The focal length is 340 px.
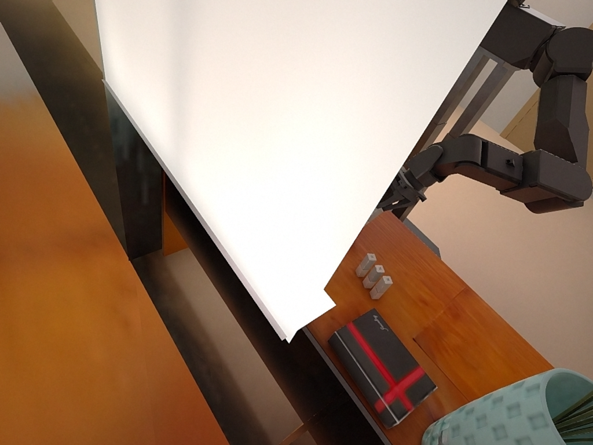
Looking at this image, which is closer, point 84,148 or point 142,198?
point 142,198

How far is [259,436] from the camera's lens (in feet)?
4.158

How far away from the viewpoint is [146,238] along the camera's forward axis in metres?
1.544

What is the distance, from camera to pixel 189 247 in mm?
1327

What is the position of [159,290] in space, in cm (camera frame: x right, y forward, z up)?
(-60.9, 152.9, -30.3)

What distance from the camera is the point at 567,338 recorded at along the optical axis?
6.610ft

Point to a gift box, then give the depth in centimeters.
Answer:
(375, 375), 69.7 centimeters

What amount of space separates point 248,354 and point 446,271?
877 mm

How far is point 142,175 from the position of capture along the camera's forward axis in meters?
1.276

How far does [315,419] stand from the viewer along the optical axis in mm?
948

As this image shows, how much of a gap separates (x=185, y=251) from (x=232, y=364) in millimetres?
599

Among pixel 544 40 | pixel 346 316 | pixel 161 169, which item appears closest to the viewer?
pixel 346 316

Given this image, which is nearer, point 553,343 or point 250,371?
point 250,371

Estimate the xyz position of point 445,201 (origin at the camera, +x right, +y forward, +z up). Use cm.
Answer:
(113.2, 260.9, 16.0)

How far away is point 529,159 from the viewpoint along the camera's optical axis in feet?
2.452

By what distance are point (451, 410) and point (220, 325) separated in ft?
3.308

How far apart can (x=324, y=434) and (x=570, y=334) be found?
190.5 cm

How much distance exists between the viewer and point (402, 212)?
153.2 cm
